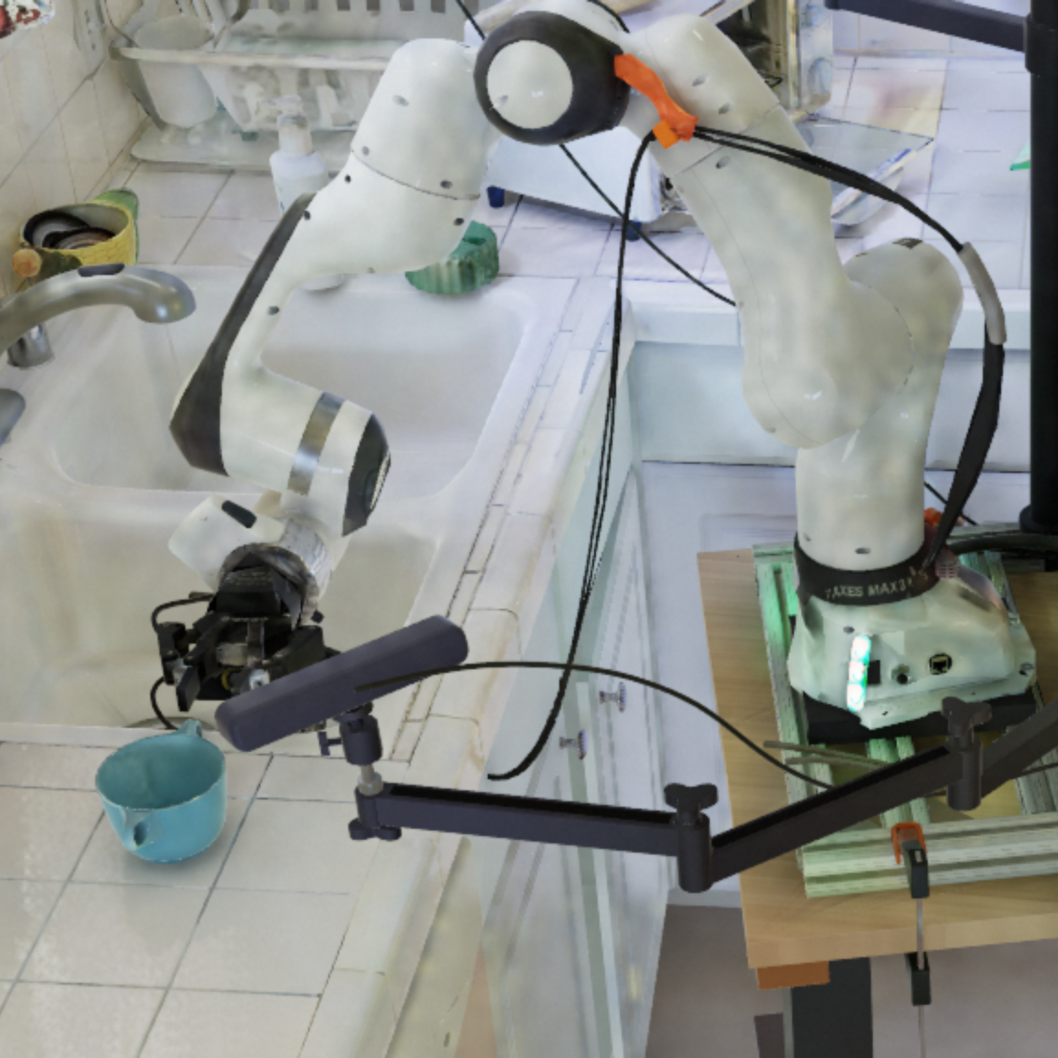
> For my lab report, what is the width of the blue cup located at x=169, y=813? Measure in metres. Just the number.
0.09
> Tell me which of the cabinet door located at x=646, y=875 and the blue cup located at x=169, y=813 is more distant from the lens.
cabinet door
